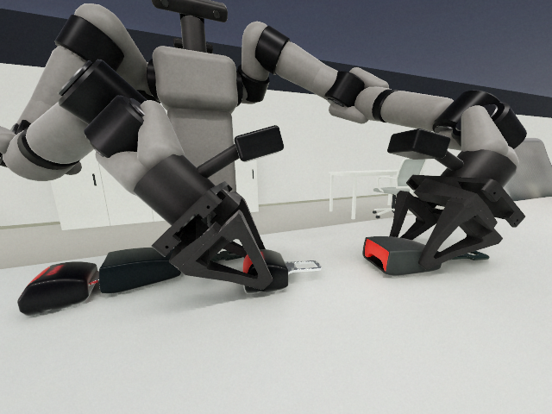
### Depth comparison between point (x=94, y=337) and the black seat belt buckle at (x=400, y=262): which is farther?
The black seat belt buckle at (x=400, y=262)

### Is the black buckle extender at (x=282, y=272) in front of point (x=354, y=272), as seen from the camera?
Yes

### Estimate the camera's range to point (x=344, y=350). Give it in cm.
14.3 centimeters

